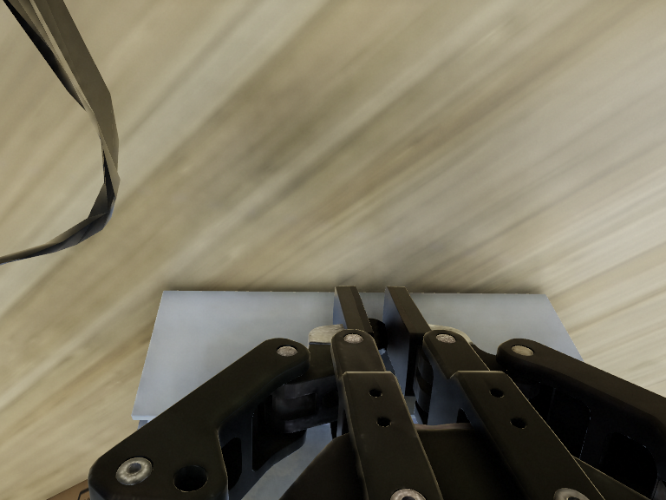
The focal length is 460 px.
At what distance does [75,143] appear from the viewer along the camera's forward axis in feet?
0.456

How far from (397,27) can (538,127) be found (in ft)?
0.190

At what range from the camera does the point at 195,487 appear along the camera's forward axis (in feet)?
0.264

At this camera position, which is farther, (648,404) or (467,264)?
(467,264)

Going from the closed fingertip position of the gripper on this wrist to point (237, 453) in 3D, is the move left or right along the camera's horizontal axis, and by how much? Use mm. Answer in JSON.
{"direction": "left", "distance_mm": 34}

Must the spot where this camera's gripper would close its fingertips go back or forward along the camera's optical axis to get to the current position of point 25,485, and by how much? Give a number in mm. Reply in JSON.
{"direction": "forward", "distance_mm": 132}

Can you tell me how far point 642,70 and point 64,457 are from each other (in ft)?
1.136

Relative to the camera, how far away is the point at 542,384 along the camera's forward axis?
0.420 ft

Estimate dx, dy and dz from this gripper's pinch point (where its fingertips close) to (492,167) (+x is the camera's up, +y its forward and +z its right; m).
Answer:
(0.051, -0.012, 0.041)

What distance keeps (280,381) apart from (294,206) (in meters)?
0.072

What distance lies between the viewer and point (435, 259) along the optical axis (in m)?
0.187

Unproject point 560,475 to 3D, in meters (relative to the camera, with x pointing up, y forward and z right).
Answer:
(-0.037, 0.078, 0.037)

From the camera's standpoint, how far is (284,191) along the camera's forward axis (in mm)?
158

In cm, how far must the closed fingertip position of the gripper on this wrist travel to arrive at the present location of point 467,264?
4.9

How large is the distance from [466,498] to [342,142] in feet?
0.342

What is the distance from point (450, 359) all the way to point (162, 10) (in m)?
0.116

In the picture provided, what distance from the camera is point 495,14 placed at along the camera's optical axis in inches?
4.97

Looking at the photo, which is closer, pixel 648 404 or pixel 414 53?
pixel 648 404

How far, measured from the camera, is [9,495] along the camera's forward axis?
0.312 m

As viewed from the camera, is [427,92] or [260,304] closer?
[427,92]

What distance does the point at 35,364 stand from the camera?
0.213 metres

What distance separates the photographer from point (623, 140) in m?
0.157

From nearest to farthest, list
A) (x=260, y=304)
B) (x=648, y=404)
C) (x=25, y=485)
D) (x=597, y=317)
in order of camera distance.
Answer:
(x=648, y=404) < (x=260, y=304) < (x=597, y=317) < (x=25, y=485)

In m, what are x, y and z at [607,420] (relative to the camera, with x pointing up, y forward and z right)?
(-0.038, 0.107, 0.061)

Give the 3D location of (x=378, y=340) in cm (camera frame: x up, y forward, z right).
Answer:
(-3.2, 16.2, 1.5)

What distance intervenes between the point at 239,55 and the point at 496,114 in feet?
0.262

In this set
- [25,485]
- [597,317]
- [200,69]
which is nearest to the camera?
[200,69]
